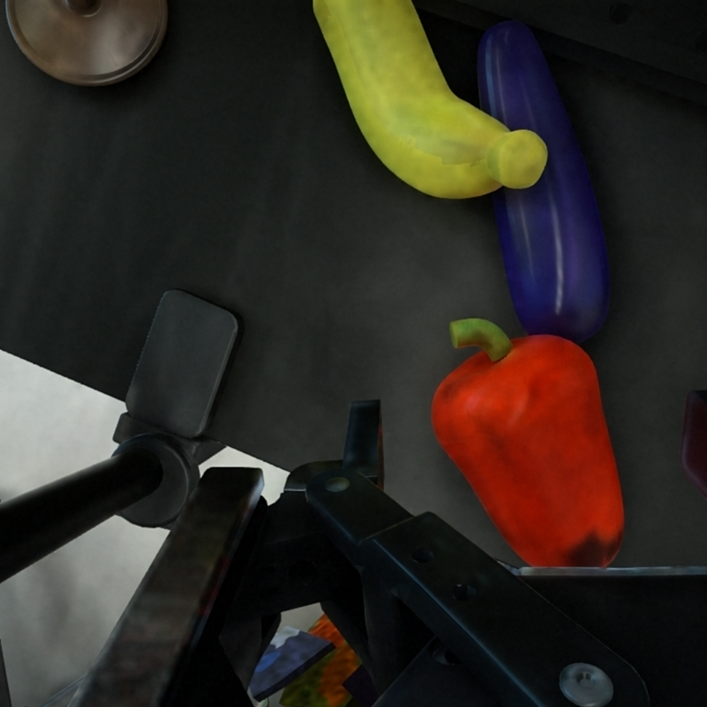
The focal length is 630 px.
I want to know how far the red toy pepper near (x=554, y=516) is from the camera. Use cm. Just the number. 16.8
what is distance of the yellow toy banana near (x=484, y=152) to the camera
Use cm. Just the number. 16.4
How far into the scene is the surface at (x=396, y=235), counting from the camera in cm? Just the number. 20.9
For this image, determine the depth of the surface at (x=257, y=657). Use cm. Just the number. 10.8
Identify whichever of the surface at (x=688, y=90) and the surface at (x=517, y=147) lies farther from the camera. surface at (x=688, y=90)
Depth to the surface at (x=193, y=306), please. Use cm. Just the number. 20.9
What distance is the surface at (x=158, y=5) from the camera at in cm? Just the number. 21.0
